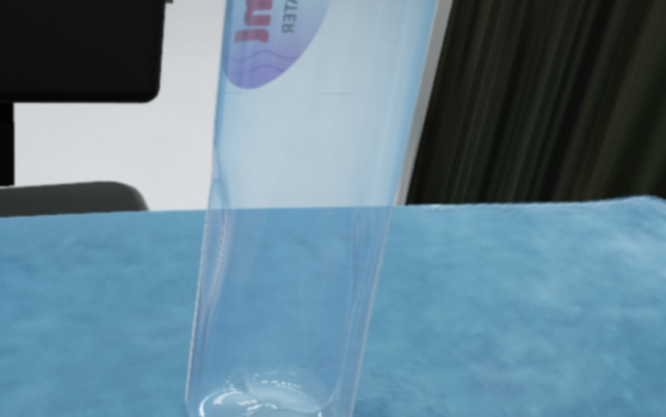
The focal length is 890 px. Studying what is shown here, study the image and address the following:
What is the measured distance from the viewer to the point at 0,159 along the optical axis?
3.525 ft

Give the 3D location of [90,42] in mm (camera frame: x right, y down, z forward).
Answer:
(-277, -189, 1005)

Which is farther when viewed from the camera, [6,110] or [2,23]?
[6,110]

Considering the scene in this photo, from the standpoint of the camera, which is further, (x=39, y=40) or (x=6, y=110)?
(x=6, y=110)

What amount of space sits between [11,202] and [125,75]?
0.198 m

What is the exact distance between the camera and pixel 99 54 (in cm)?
101.5

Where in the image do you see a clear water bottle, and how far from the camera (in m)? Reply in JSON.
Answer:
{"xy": [330, 132], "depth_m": 0.247}

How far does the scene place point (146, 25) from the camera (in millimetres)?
1022

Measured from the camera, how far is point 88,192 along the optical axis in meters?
1.039

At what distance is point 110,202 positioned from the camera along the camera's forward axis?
3.363ft

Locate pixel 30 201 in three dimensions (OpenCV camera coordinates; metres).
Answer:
(-0.346, -0.008, 0.997)

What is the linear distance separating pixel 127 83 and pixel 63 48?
84 mm

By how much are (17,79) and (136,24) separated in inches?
5.86

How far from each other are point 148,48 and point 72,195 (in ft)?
0.637

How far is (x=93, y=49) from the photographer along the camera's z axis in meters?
1.010

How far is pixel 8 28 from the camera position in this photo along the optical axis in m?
0.962

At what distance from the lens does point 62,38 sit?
39.00 inches
